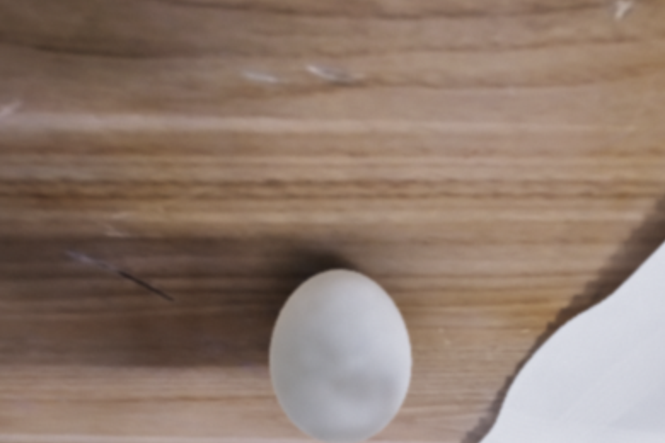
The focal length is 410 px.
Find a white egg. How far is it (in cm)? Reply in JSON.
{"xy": [321, 345], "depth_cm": 10.7}
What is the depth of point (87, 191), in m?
0.120
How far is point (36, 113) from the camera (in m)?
0.105
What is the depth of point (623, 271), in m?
0.137
